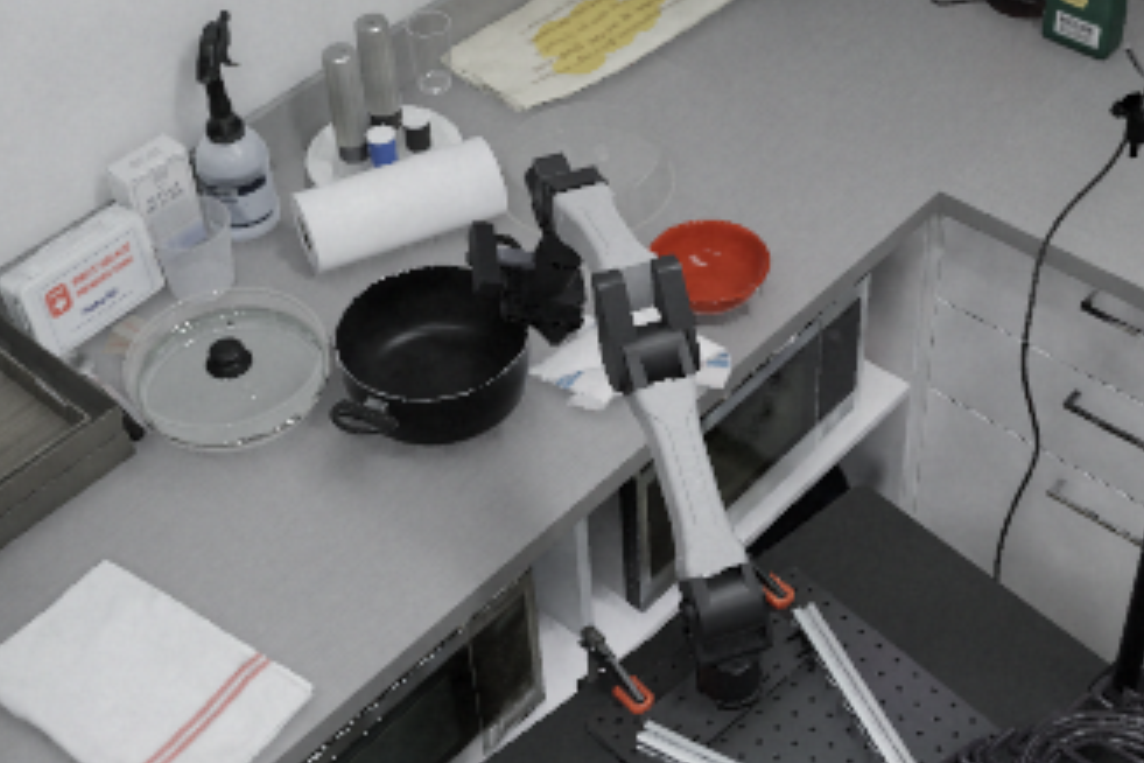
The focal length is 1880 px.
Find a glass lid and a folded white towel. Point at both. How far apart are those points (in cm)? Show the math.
Glass lid: pixel (260, 390), depth ≈ 230.4 cm
Folded white towel: pixel (138, 694), depth ≈ 206.8 cm
Gap in the image plane ≈ 33.5 cm
Depth gap = 230.4 − 206.8 = 23.6 cm
Total distance = √(gap in the image plane² + depth gap²) = √(33.5² + 23.6²) = 41.0 cm
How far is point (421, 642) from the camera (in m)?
2.130
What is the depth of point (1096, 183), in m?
2.644
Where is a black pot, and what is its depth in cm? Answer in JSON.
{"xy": [404, 386], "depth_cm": 241.6}
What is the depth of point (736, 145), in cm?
275.4
